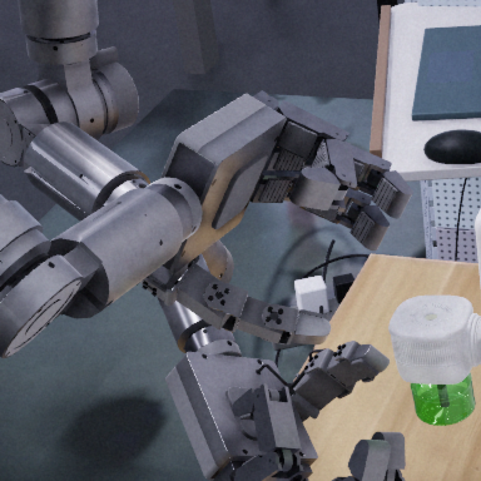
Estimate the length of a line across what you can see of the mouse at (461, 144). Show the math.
Physical size: about 4.7 cm
Edges: (461, 129), (461, 164)
Size in the image = 164 - 129 = 35 px
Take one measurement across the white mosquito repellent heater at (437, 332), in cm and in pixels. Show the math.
Physical size: about 6.6 cm
Edges: (437, 295), (437, 384)
Size in the image = 384 - 295 = 89 px
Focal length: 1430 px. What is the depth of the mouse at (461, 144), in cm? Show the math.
Depth = focal length * physical size / size in the image = 1430 * 4.7 / 35 = 192.0 cm
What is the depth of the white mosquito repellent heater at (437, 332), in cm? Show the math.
Depth = focal length * physical size / size in the image = 1430 * 6.6 / 89 = 106.0 cm
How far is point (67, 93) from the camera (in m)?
1.439
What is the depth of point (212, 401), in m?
1.115
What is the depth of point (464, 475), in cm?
127.0
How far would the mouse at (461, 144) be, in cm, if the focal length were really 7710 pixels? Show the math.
Depth = focal length * physical size / size in the image = 7710 * 4.7 / 35 = 1035.3 cm
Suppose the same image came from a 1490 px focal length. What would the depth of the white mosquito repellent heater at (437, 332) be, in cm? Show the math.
Depth = focal length * physical size / size in the image = 1490 * 6.6 / 89 = 110.5 cm
